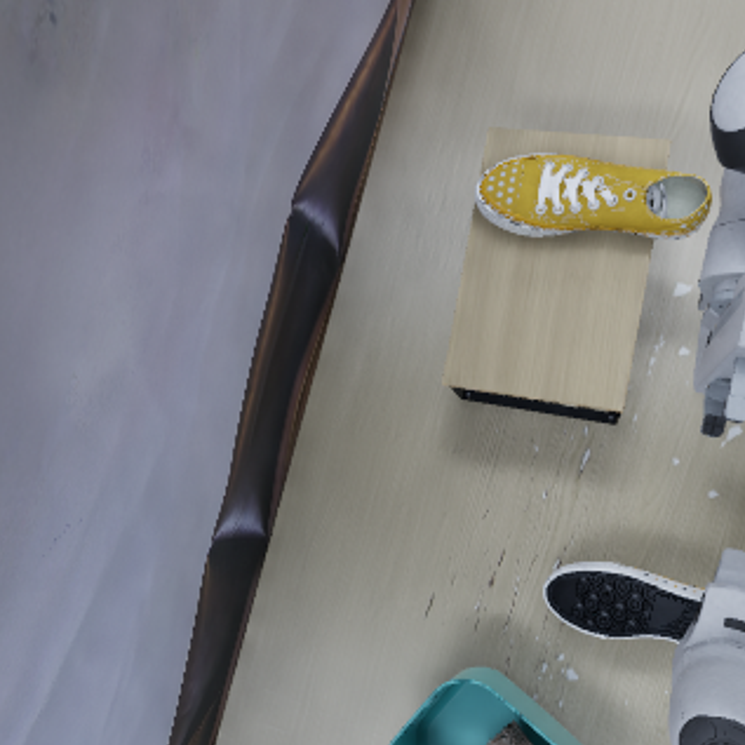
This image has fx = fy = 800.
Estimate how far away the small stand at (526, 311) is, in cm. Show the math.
Real size ≈ 19.8 cm
Endpoints: (456, 299), (636, 332)
Apparent size = √((636 − 456)² + (332 − 299)²) = 183 px
Distance = focal length × real size / apparent size = 800 × 19.8 / 183 = 86.6 cm
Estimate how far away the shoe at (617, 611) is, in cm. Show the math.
Real size ≈ 8.8 cm
Endpoints: (611, 639), (629, 566)
Apparent size = √((629 − 611)² + (639 − 566)²) = 75 px
Distance = focal length × real size / apparent size = 800 × 8.8 / 75 = 93.9 cm
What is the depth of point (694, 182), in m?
0.83
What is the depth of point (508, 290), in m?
0.89
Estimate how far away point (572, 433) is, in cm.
102.4
